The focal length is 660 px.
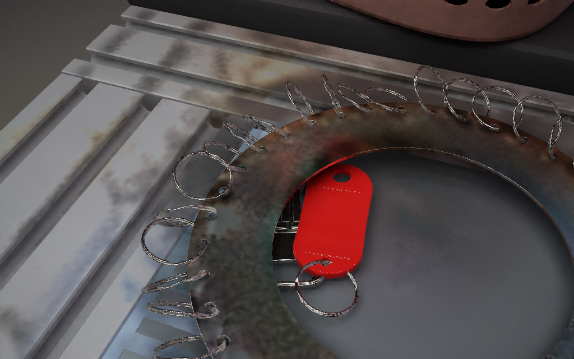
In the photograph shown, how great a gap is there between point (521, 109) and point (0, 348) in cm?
18.8

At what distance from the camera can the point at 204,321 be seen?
17.8 centimetres

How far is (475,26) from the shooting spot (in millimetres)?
283

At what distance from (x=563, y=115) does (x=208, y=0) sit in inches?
6.99

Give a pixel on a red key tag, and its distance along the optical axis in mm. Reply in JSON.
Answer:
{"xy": [332, 234], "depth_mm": 210}

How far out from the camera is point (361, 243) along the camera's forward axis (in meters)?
0.21

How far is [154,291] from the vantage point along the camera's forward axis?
0.594 feet

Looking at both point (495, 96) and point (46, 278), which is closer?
point (46, 278)

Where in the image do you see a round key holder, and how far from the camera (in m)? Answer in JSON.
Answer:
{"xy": [289, 163], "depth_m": 0.220}

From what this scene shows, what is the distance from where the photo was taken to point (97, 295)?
0.685ft

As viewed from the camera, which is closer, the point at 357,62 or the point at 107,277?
the point at 107,277

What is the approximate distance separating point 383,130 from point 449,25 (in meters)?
0.08

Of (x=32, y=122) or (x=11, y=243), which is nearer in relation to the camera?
(x=11, y=243)

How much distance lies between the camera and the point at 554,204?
20.8 centimetres

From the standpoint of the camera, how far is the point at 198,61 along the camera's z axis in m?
0.29

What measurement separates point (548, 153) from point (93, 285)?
157mm

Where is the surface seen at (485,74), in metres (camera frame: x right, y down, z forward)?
(0.091, -0.048, 0.304)

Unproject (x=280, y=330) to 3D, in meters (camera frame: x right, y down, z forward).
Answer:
(-0.002, 0.040, 0.176)

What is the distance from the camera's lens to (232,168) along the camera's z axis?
8.53 inches
